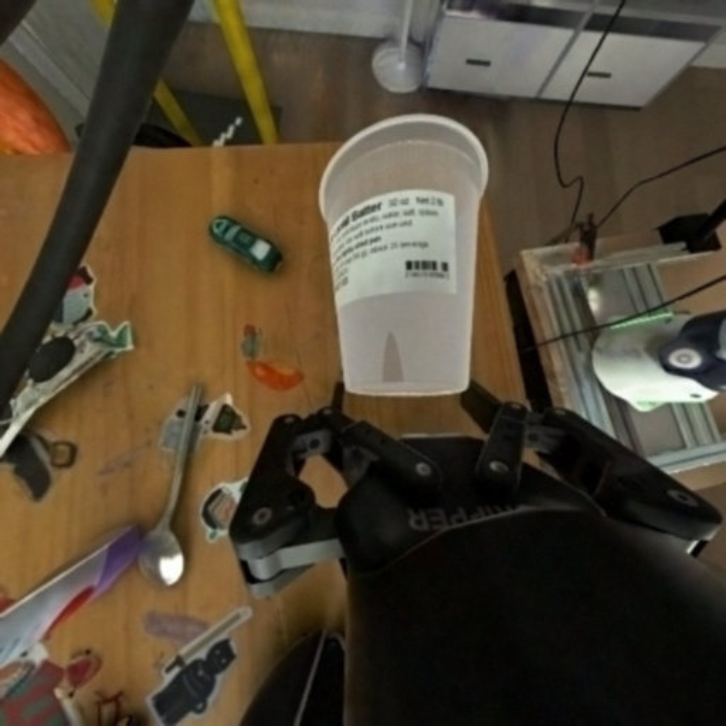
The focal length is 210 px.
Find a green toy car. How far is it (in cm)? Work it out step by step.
Pixel: (221, 224)
Edges: (211, 223), (280, 265)
Apparent size = √((280 − 211)² + (265 − 223)²) = 81 px
True size ≈ 7.2 cm
Distance from the camera = focal length × true size ÷ apparent size = 210 × 7.2 ÷ 81 = 18.7 cm
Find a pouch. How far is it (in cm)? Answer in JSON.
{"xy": [58, 593], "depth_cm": 12.6}
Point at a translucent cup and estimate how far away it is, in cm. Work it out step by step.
Pixel: (379, 246)
Edges: (403, 115), (403, 395)
Apparent size = 395 − 115 = 280 px
True size ≈ 14.1 cm
Distance from the camera = focal length × true size ÷ apparent size = 210 × 14.1 ÷ 280 = 10.6 cm
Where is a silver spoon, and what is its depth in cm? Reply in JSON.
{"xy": [160, 553], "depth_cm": 16.1}
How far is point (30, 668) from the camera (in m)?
0.162
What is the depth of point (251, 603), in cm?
17.3
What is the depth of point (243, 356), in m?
0.198
